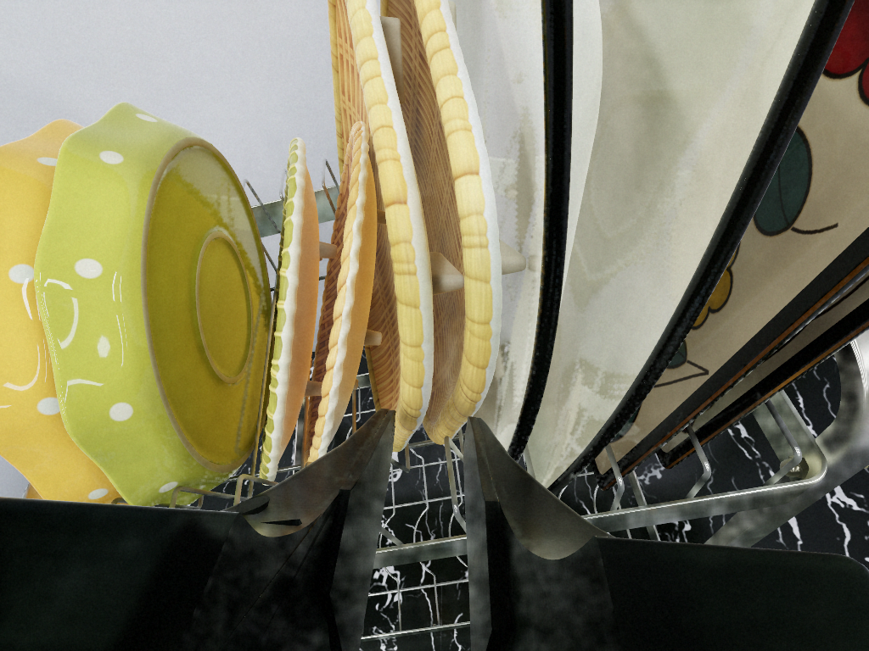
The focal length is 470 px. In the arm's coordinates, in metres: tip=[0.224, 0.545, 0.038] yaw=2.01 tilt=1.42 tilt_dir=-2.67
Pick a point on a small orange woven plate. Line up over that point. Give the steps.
Small orange woven plate: at (348, 229)
Where the gripper would land: (472, 496)
Error right in the picture ≈ -0.029 m
Error up in the picture ≈ 0.062 m
Picture right, in the arm's axes = (cos(yaw), sin(yaw)) = (cos(2.01), sin(2.01)) = (-0.425, 0.905)
Picture up, in the arm's axes = (-sin(yaw), cos(yaw)) = (-0.905, -0.425)
Move = error right · picture right + error up · picture up = -0.029 · (-0.425, 0.905) + 0.062 · (-0.905, -0.425) = (-0.044, -0.053) m
Goal = tip + move = (0.224, 0.545) + (-0.044, -0.053) = (0.180, 0.492) m
Length of the move = √((-0.044)² + (-0.053)²) = 0.069 m
Lined up before the move (within 0.02 m)? 0.069 ≥ 0.02, so no
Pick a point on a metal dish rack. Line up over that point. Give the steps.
Metal dish rack: at (754, 508)
Where the gripper would land: (472, 496)
Error right in the picture ≈ 0.117 m
Error up in the picture ≈ -0.003 m
Picture right, in the arm's axes = (cos(yaw), sin(yaw)) = (cos(2.01), sin(2.01)) = (-0.425, 0.905)
Picture up, in the arm's axes = (-sin(yaw), cos(yaw)) = (-0.905, -0.425)
Move = error right · picture right + error up · picture up = 0.117 · (-0.425, 0.905) + (-0.003) · (-0.905, -0.425) = (-0.047, 0.107) m
Goal = tip + move = (0.224, 0.545) + (-0.047, 0.107) = (0.177, 0.652) m
Length of the move = √((-0.047)² + 0.107²) = 0.117 m
Lined up before the move (within 0.02 m)? 0.117 ≥ 0.02, so no
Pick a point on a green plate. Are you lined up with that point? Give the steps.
Green plate: at (131, 332)
Where the gripper would land: (472, 496)
Error right in the picture ≈ -0.103 m
Error up in the picture ≈ 0.024 m
Picture right, in the arm's axes = (cos(yaw), sin(yaw)) = (cos(2.01), sin(2.01)) = (-0.425, 0.905)
Picture up, in the arm's axes = (-sin(yaw), cos(yaw)) = (-0.905, -0.425)
Move = error right · picture right + error up · picture up = -0.103 · (-0.425, 0.905) + 0.024 · (-0.905, -0.425) = (0.022, -0.103) m
Goal = tip + move = (0.224, 0.545) + (0.022, -0.103) = (0.246, 0.442) m
Length of the move = √(0.022² + (-0.103)²) = 0.105 m
Lined up (within 0.02 m)? 0.105 ≥ 0.02, so no
